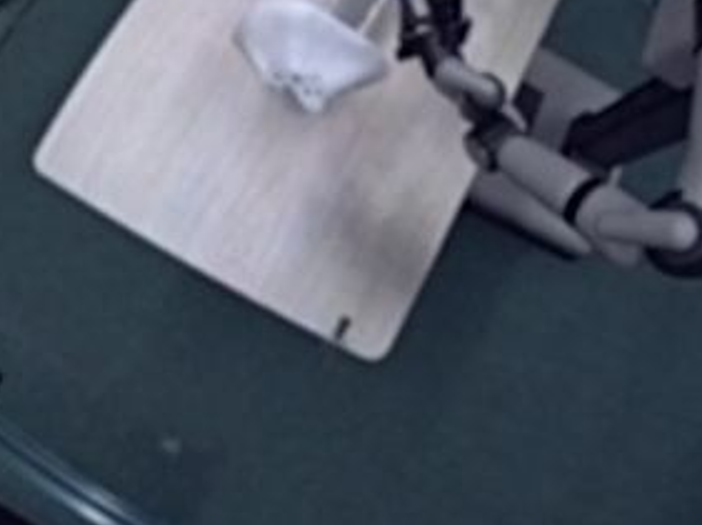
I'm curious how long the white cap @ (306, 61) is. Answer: Around 16 centimetres.
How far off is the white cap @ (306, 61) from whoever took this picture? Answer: Around 61 centimetres.
